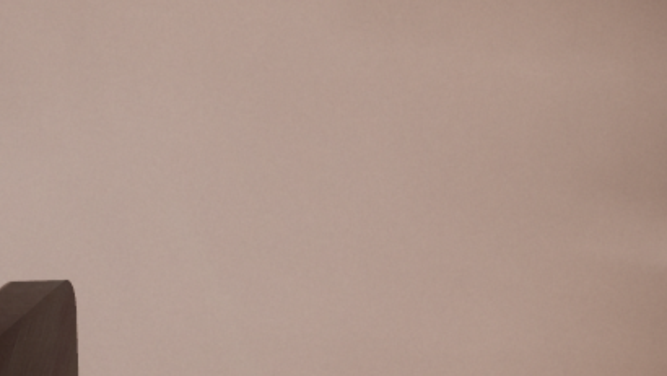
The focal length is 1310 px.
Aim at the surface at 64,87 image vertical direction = up
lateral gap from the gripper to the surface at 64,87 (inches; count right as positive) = -3.0
